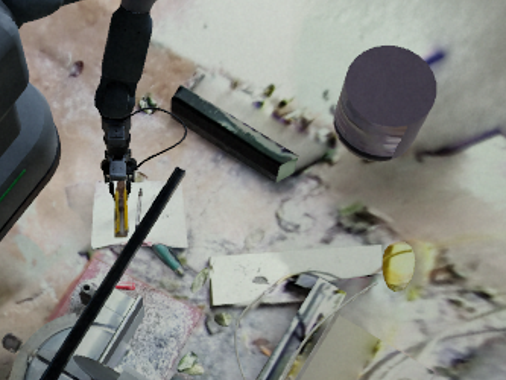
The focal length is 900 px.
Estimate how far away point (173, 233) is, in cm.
237.4
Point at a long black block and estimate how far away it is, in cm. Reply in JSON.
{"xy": [224, 123], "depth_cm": 239.5}
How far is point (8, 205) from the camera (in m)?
2.261
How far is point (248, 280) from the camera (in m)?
2.301
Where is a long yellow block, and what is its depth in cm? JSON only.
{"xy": [120, 230], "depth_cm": 234.2}
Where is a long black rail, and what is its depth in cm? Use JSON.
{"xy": [129, 251], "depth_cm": 221.3}
